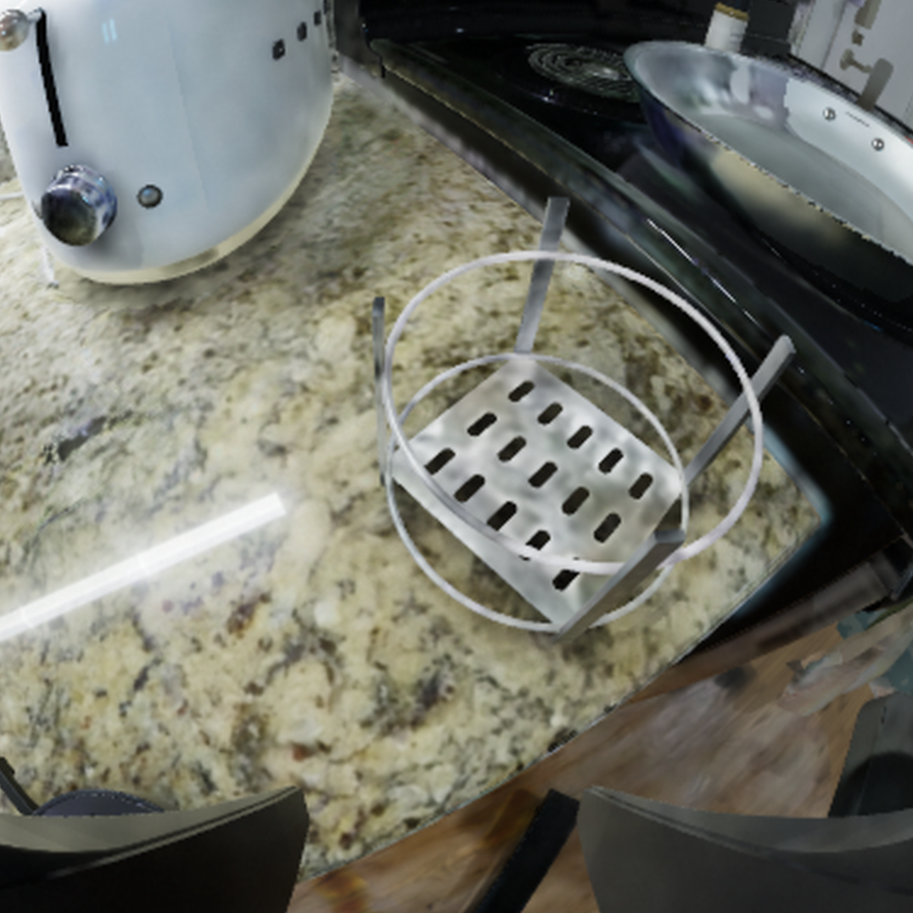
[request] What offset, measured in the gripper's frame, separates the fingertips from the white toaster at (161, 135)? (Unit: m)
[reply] left: 0.135; up: 0.181; forward: 0.169
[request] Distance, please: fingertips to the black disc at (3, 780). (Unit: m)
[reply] 0.165
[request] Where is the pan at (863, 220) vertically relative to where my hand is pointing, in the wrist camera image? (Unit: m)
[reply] up: 0.168
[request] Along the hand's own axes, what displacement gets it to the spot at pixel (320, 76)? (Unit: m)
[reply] left: 0.085; up: 0.258; forward: 0.296
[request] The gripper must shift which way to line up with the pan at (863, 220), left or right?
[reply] right
